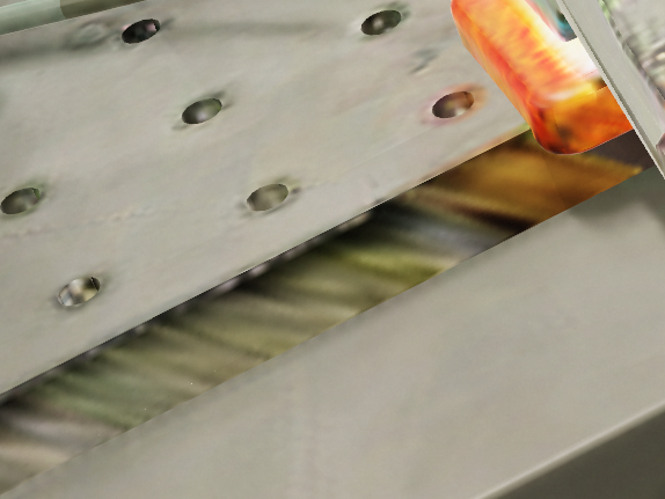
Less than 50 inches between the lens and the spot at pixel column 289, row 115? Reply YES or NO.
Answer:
YES.
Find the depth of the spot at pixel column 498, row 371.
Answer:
20.9 inches.
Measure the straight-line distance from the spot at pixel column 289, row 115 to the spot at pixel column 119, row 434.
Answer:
1.9 inches.
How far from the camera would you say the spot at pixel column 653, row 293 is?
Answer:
21.0 inches.
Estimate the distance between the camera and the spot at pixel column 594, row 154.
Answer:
21.7 inches.
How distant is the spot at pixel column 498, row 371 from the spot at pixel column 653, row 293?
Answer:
0.8 inches.
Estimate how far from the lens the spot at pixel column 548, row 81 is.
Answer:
21.4 inches.
